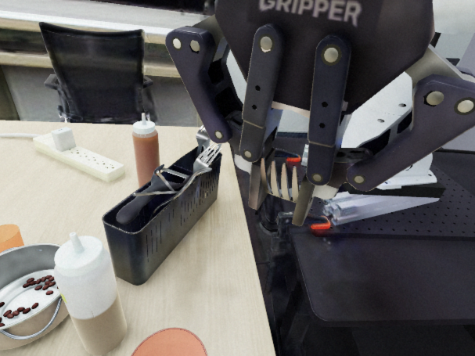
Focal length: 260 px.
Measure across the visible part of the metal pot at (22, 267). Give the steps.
True span ≈ 12.3 cm
Edges: (2, 251), (13, 348)
Span in pixels = √((13 - 2)² + (348 - 251)²) = 98 px
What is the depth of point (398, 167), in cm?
10.9
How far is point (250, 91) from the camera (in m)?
0.114
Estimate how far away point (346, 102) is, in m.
0.107
